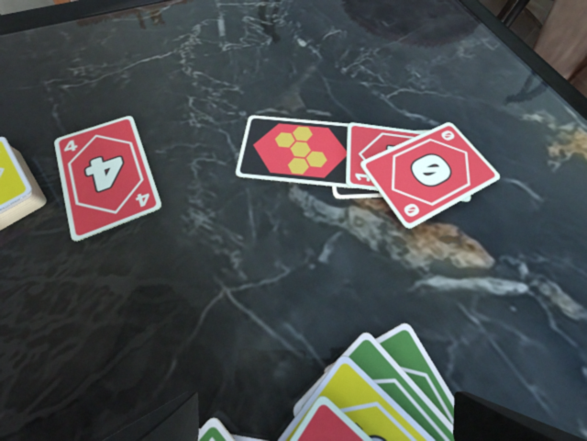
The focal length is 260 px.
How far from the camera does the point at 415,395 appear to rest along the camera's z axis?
131 millimetres

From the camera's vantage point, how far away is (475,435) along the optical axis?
0.207ft

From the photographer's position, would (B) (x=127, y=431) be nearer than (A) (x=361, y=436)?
Yes

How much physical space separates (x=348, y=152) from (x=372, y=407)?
151mm

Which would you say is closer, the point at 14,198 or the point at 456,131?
the point at 14,198

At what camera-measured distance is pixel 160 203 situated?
0.17 meters

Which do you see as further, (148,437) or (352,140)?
(352,140)

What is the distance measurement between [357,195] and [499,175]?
0.10 m

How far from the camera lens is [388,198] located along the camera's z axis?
16.9cm

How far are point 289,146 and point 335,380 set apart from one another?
150mm

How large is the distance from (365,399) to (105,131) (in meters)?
0.24

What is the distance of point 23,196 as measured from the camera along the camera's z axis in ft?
0.52

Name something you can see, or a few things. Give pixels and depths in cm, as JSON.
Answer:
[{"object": "yellow card", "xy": [359, 401], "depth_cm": 12.7}, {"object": "green card", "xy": [401, 344], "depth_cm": 14.1}, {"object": "red card", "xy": [102, 161], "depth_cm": 18.0}]

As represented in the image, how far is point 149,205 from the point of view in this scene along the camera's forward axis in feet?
0.55

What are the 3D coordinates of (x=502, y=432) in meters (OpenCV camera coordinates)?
(0.045, 0.045, 0.055)

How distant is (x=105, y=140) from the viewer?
0.19m

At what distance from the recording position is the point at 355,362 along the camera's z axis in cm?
13.5

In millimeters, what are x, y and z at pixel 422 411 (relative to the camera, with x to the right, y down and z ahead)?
(64, 95, 128)
